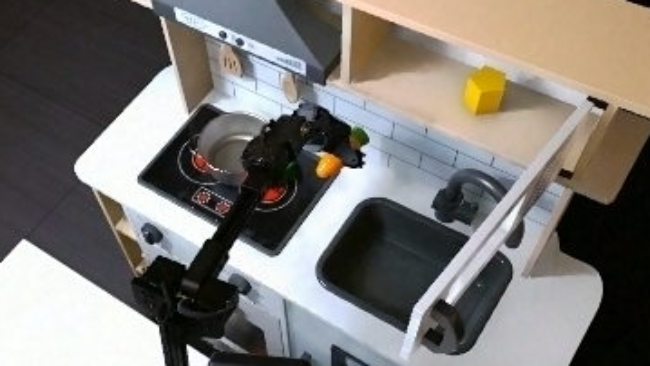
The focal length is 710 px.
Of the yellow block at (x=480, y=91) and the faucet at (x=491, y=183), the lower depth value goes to the yellow block.
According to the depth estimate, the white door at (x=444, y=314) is 61cm from the camera.
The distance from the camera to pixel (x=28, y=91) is 199cm.
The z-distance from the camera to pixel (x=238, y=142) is 117cm.
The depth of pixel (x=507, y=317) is 99cm.
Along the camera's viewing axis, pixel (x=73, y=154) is 186cm out.
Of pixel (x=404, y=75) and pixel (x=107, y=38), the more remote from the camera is pixel (x=107, y=38).
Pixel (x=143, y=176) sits 113cm from the camera.
